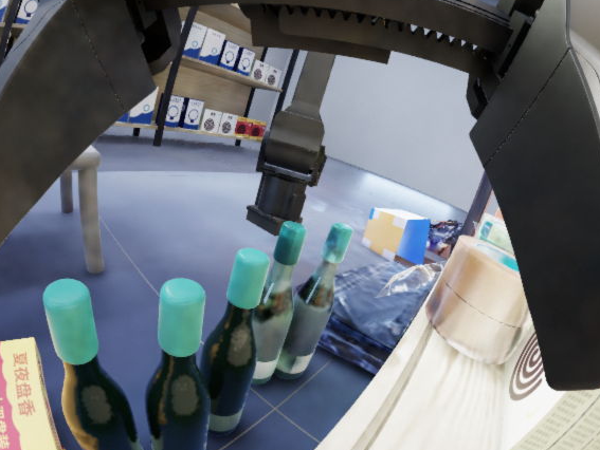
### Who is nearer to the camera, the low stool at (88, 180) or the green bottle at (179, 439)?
The green bottle.

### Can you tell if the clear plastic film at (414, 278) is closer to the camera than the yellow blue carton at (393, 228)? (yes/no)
Yes.

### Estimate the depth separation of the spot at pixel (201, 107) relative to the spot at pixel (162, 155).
About 341 millimeters.

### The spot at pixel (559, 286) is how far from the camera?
About 27 millimeters.

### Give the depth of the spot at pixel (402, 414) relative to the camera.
About 159 millimeters.

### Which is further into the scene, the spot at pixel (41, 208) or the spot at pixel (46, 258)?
The spot at pixel (41, 208).

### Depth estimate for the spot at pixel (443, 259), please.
About 926 millimeters.

